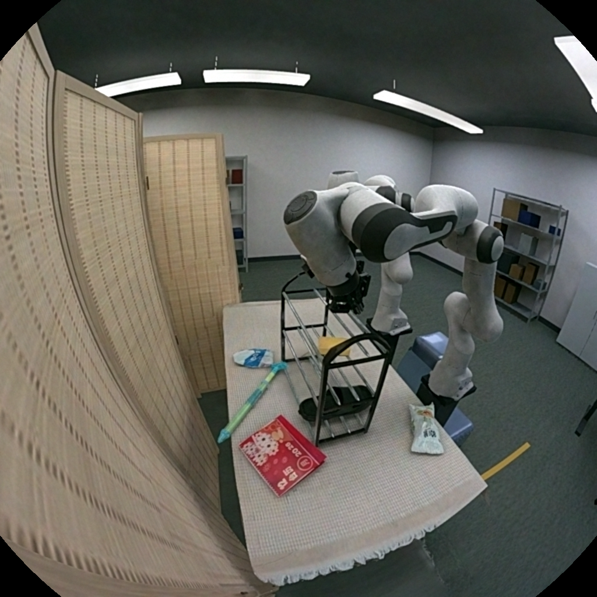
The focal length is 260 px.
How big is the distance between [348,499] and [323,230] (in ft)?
2.209

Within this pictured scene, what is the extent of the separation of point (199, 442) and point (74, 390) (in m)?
0.991

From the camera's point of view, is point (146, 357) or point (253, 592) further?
point (146, 357)

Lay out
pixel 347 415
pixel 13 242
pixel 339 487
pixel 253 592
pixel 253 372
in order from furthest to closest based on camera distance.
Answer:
pixel 253 372 → pixel 347 415 → pixel 339 487 → pixel 253 592 → pixel 13 242

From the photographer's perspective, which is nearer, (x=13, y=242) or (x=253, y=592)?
(x=13, y=242)

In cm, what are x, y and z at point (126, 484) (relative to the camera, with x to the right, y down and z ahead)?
(-20.6, 22.3, 21.0)

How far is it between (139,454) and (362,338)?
51.0 centimetres

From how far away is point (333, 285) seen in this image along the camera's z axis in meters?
0.527

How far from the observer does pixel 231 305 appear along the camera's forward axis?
5.040 ft

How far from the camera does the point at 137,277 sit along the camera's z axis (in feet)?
2.208

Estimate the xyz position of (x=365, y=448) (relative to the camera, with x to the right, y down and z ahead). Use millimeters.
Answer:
(211, 469, 711)

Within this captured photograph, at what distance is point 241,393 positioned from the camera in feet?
2.991

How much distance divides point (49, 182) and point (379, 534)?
1.004 m

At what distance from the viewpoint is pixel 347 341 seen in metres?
0.563

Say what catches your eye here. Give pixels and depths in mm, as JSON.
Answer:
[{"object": "red desk calendar", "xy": [284, 461], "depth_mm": 639}, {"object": "white snack bag", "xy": [428, 434], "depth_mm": 705}, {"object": "shoe rack", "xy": [381, 342], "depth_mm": 583}]

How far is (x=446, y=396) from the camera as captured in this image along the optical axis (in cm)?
86.8

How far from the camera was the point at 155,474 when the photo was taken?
1.213ft

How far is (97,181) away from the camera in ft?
1.391
